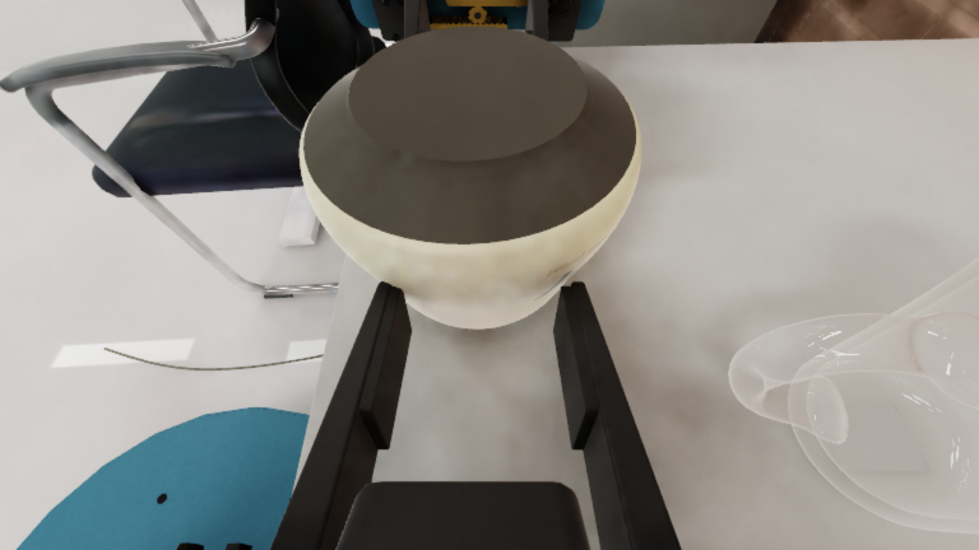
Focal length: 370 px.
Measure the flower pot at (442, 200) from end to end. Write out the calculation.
Actual span ≈ 9.1 cm
Endpoints: (366, 270), (573, 56)
Span in pixels = sqrt((573 - 366)^2 + (270 - 56)^2) = 298 px
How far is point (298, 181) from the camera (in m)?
0.69
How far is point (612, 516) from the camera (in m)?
0.08
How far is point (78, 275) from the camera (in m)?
1.08
